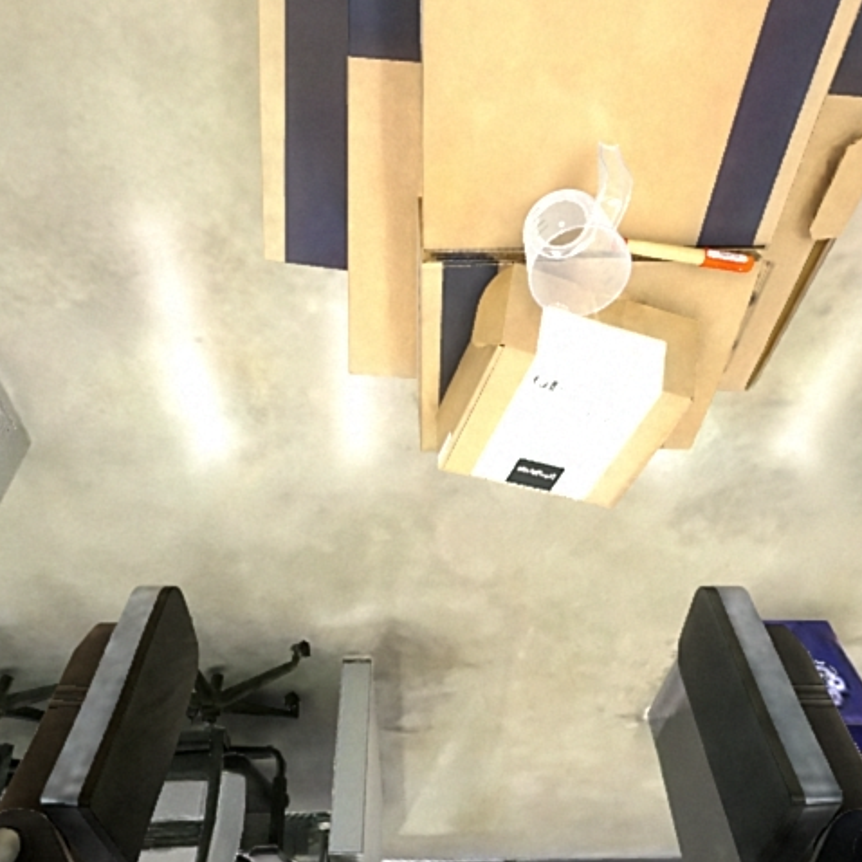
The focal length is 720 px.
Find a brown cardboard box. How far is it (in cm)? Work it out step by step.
Position in the image: (525, 55)
Edges: (421, 69), (836, 69)
Span in the image = 836 - 421 = 415 px
Actual span ≈ 31.6 cm
Distance = focal length × actual span / span in the image = 720 × 31.6 / 415 = 54.8 cm
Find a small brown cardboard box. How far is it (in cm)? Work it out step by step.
Position in the image: (596, 412)
Edges: (460, 360), (674, 428)
Span in the image = √((674 - 460)² + (428 - 360)²) = 225 px
Actual span ≈ 21.6 cm
Distance = focal length × actual span / span in the image = 720 × 21.6 / 225 = 69.1 cm
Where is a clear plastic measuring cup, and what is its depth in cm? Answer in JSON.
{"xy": [558, 242], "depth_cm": 64.1}
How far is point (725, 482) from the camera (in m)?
1.95
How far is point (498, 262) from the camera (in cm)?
65.4
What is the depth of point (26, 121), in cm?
124.0
